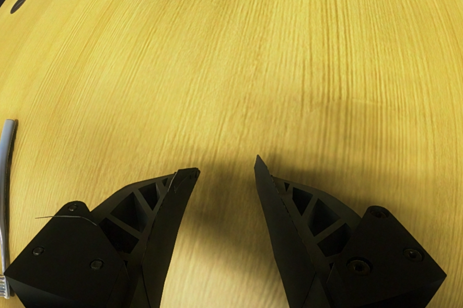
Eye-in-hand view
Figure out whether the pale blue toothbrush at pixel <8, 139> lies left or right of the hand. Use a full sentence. The lateral correction needed for the pale blue toothbrush is to the left.
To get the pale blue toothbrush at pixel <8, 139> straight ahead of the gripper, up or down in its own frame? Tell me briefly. Shift down.
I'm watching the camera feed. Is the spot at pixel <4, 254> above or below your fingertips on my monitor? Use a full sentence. The spot at pixel <4, 254> appears below the fingertips in the picture.
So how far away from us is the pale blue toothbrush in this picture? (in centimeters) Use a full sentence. In this image, the depth of the pale blue toothbrush is roughly 20.1 cm.
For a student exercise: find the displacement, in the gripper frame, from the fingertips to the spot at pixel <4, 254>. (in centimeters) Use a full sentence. Measured from the fingertips in the gripper frame, the spot at pixel <4, 254> lies 21.3 cm left, 10.6 cm down and 0.5 cm forward.
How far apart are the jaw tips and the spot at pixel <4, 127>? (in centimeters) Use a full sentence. The gap from the gripper tips to the spot at pixel <4, 127> is around 25.2 cm.
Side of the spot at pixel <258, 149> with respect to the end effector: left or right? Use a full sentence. Aligning the TCP with the spot at pixel <258, 149> requires a shift to the right.
